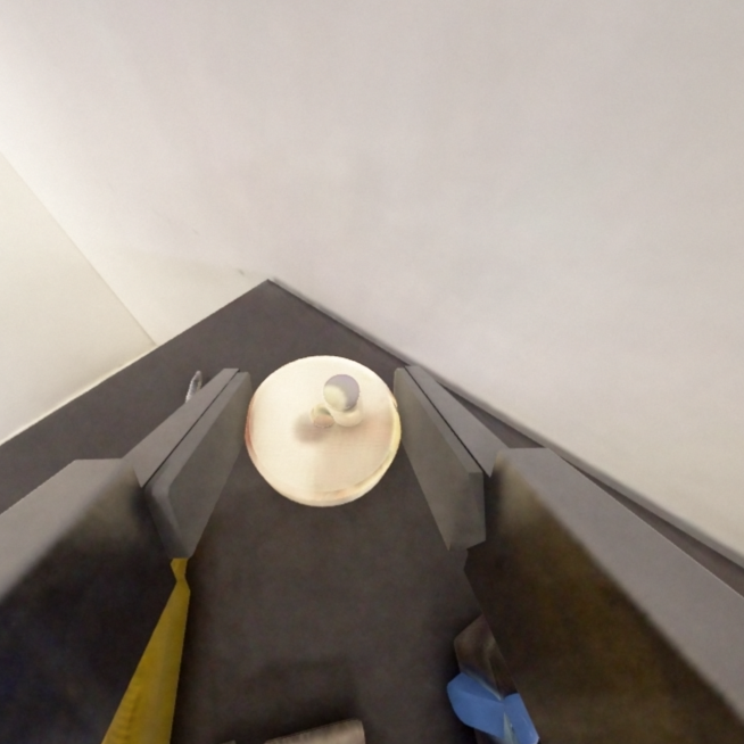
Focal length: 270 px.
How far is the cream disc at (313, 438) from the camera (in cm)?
7.2
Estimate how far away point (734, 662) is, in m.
0.016
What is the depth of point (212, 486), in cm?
4.9
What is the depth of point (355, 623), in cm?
8.3
